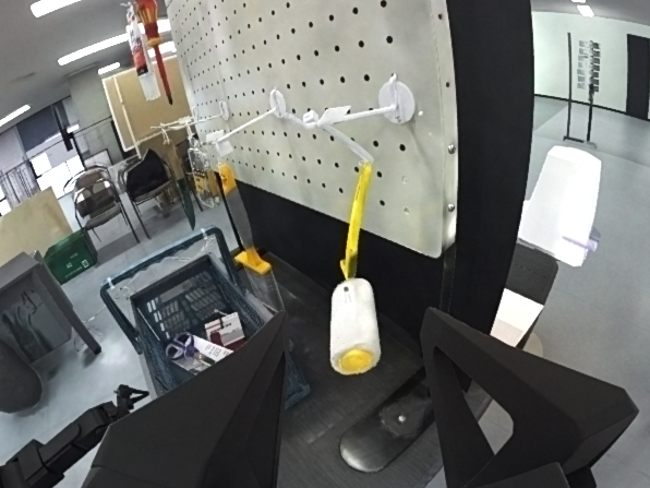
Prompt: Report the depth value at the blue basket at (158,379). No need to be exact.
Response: 38 cm

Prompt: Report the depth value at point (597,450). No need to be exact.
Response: 3 cm

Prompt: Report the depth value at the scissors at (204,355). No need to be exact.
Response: 52 cm

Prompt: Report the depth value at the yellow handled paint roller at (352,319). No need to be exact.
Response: 24 cm

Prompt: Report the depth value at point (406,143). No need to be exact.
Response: 23 cm

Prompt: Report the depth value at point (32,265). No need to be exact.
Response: 115 cm

